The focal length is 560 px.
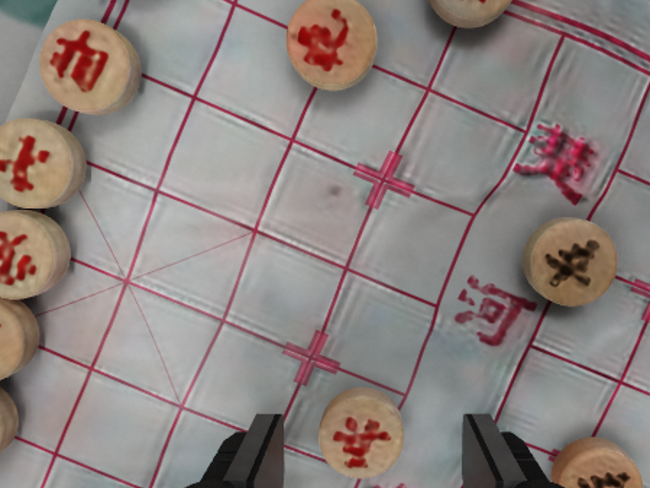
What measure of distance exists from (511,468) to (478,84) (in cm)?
10.1

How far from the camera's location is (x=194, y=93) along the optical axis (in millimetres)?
163

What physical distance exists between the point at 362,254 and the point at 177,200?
5.6cm

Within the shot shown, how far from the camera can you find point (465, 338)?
165mm

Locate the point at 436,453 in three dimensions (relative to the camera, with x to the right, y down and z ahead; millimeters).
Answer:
(34, 64, 170)

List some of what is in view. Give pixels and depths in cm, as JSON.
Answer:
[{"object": "wooden chess piece red cannon", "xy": [323, 44], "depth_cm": 14.9}, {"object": "red elephant chess disc", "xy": [81, 76], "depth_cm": 15.4}]

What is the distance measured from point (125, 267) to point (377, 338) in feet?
0.25

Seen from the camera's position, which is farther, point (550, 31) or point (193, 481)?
point (193, 481)

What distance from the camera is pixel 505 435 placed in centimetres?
14.4

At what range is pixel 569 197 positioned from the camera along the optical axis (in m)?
0.16

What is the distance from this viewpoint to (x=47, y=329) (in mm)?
175

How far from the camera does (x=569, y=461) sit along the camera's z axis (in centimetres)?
15.9

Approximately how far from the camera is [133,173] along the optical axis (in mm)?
166

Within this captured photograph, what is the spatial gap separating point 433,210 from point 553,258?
0.118 feet

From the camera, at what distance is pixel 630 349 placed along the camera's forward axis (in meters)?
0.16

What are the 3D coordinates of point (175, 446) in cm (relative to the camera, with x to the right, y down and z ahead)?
(-4.5, 6.1, 17.4)
